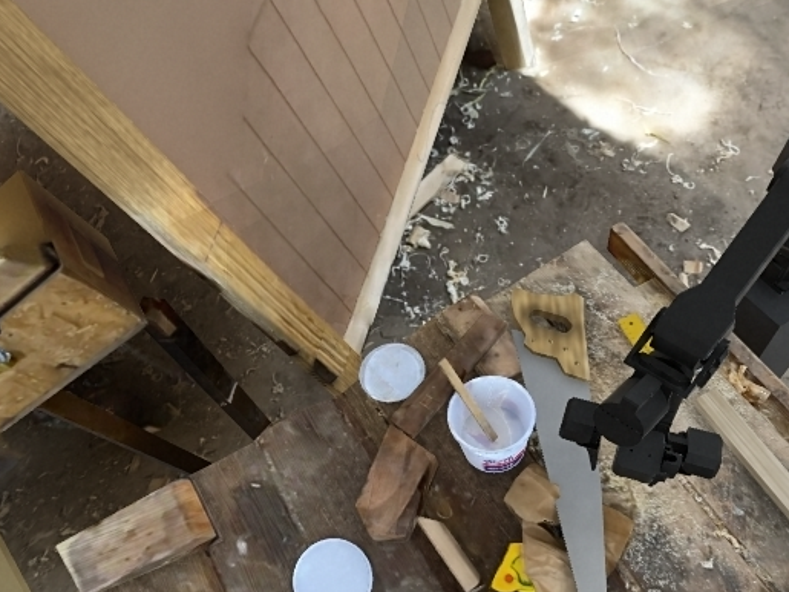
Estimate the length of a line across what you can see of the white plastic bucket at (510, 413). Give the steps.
True span ≈ 15.1 cm
Opposite edges: (473, 379), (516, 464)
Span in pixels = √((516 - 473)² + (464 - 379)²) = 95 px
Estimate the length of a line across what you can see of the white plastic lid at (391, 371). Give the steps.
True span ≈ 11.6 cm
Opposite edges: (368, 395), (415, 348)
Span in pixels = √((415 - 368)² + (395 - 348)²) = 66 px
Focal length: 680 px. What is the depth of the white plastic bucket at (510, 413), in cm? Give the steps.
Depth = focal length · true span / span in pixels = 680 · 15.1 / 95 = 108.1 cm
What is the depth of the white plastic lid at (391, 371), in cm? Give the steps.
Depth = focal length · true span / span in pixels = 680 · 11.6 / 66 = 119.5 cm
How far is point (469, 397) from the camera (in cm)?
100.2
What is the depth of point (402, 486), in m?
1.024
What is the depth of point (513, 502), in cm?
98.3
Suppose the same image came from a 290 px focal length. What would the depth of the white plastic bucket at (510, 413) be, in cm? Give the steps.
Depth = focal length · true span / span in pixels = 290 · 15.1 / 95 = 46.1 cm
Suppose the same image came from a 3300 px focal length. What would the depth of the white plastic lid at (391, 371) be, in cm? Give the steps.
Depth = focal length · true span / span in pixels = 3300 · 11.6 / 66 = 580.0 cm
